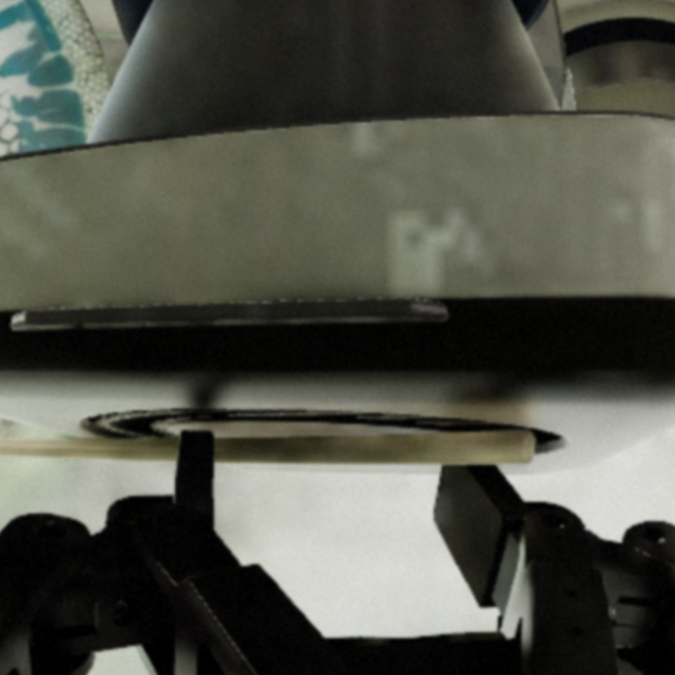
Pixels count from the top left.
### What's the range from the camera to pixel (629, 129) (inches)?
Maybe 3.9 in.

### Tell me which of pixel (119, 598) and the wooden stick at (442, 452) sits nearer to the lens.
I'd say pixel (119, 598).

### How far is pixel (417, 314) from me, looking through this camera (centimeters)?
About 9.6 cm.

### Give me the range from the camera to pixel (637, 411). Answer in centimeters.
The camera is 12.0 cm from pixel (637, 411).

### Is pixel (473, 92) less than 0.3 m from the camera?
yep

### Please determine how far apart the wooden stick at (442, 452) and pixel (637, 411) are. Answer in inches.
1.6 in

